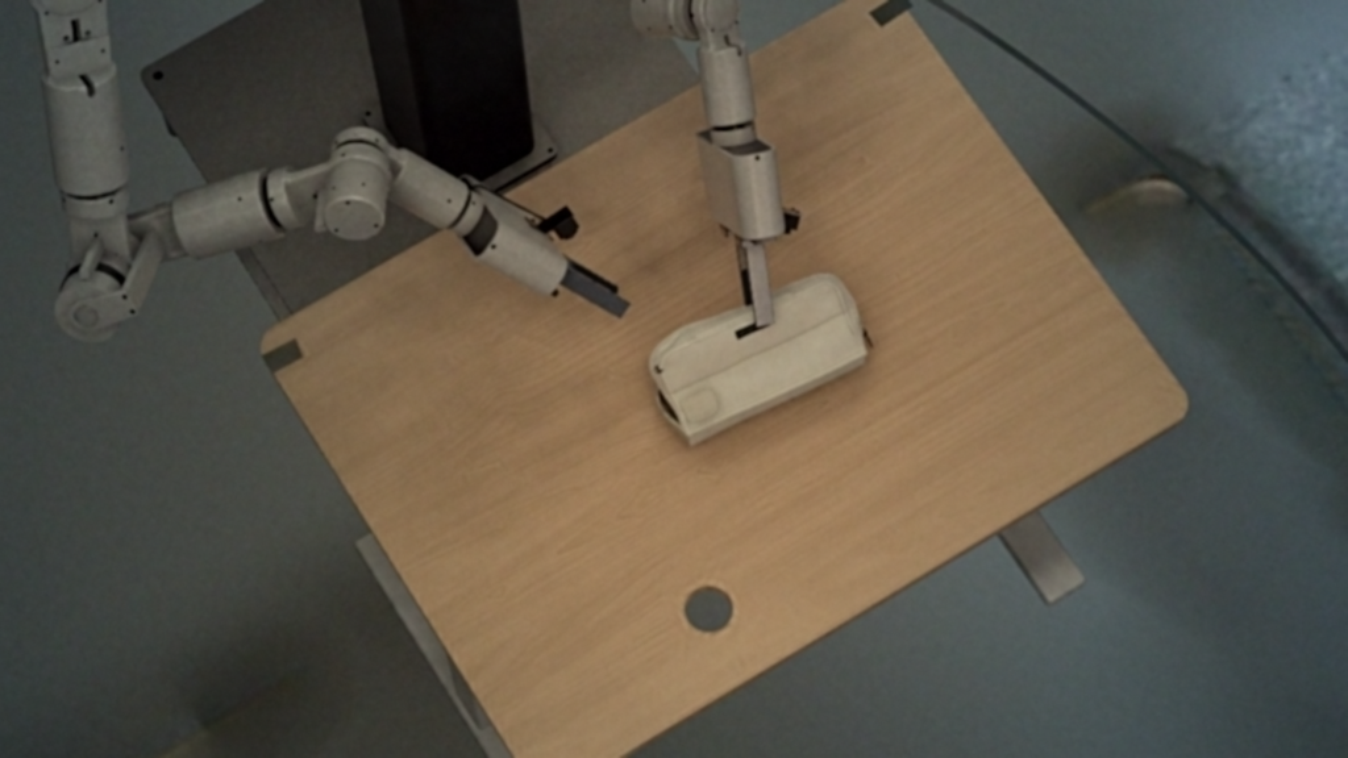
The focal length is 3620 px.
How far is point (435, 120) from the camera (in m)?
4.090
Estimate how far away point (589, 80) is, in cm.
436.6
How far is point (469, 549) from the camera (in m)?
3.743
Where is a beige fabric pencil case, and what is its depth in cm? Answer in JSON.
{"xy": [740, 358], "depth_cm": 373.3}
